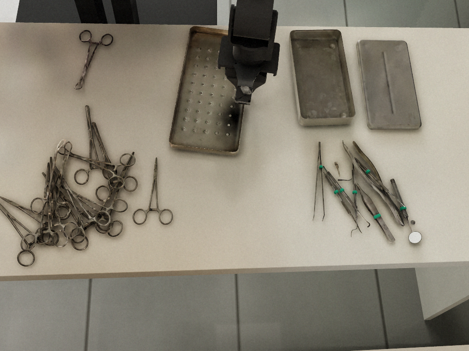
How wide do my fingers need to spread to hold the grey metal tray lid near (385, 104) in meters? 0.106 metres
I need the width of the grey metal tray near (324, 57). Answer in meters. 0.108 metres
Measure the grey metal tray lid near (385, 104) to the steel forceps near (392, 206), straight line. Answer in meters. 0.205 metres
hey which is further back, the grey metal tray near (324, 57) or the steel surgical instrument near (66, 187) the grey metal tray
